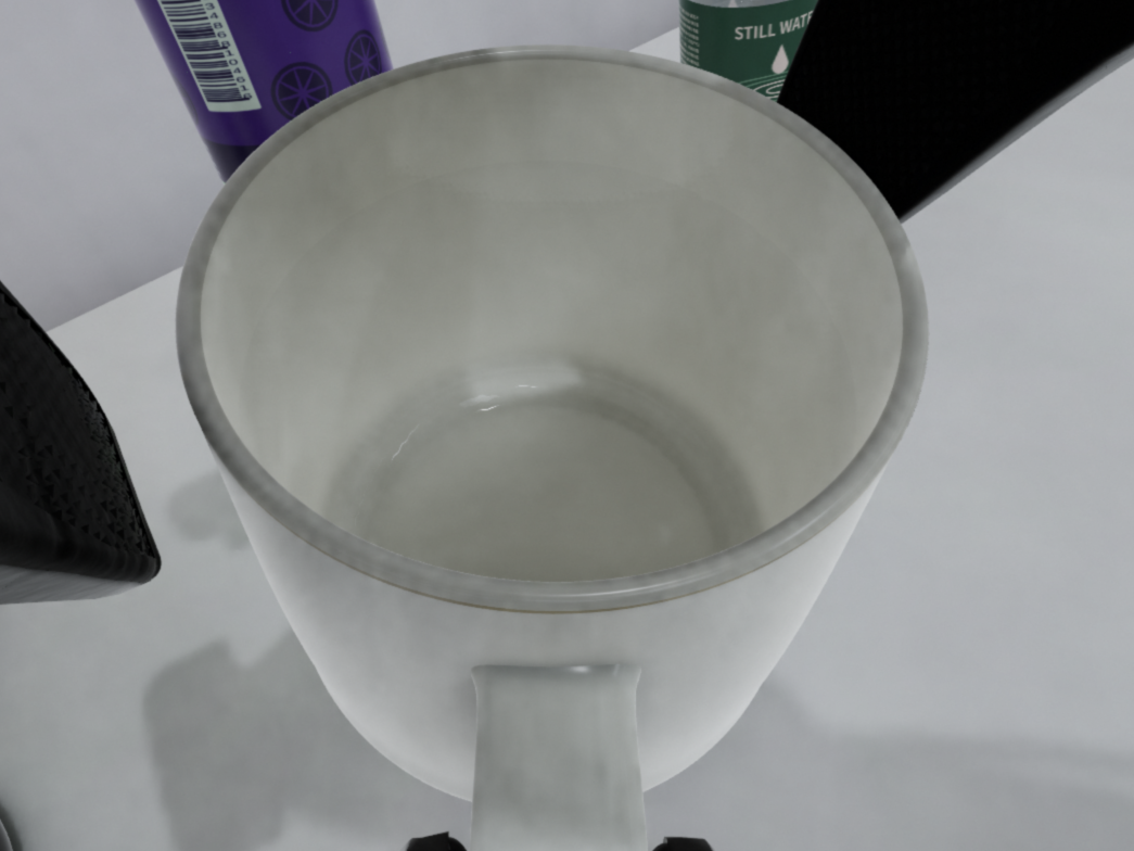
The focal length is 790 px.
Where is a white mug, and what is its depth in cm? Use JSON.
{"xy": [448, 421], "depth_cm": 17.6}
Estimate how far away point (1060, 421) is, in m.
0.245
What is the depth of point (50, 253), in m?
0.357
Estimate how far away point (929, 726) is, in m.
0.189
